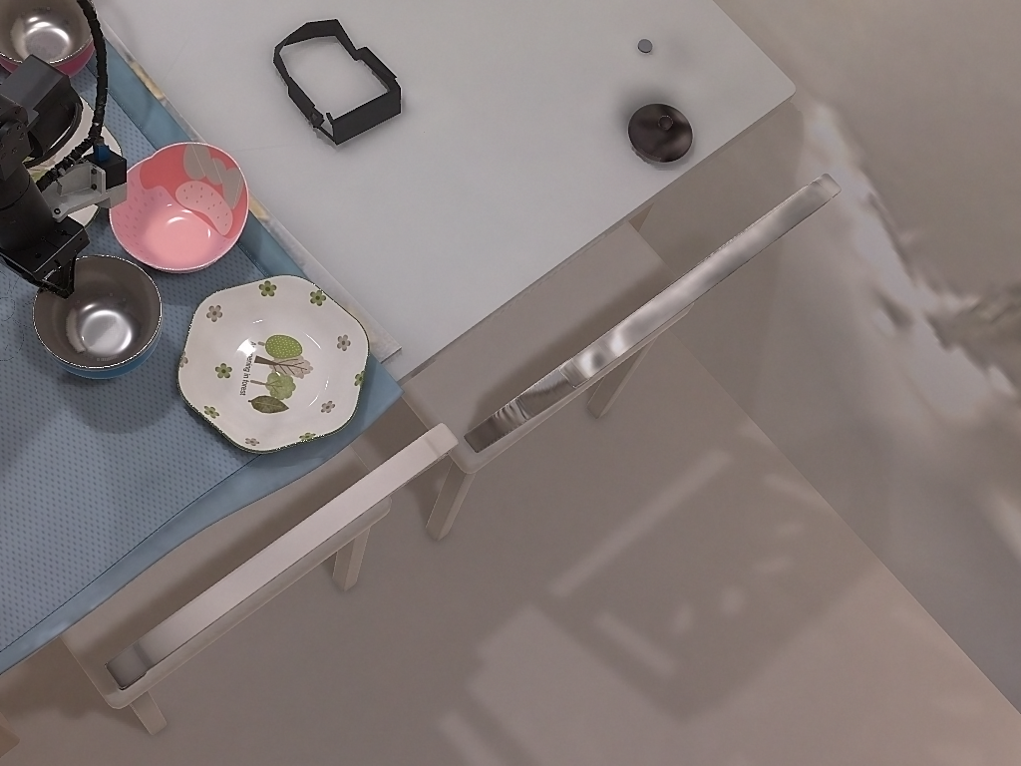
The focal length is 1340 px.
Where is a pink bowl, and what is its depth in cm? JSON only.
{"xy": [190, 191], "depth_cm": 143.5}
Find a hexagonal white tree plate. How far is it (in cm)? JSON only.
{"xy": [247, 337], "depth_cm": 140.3}
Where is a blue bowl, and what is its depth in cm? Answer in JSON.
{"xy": [98, 333], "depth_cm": 132.7}
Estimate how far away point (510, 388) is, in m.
1.75
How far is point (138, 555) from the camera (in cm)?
130.7
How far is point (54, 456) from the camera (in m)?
1.33
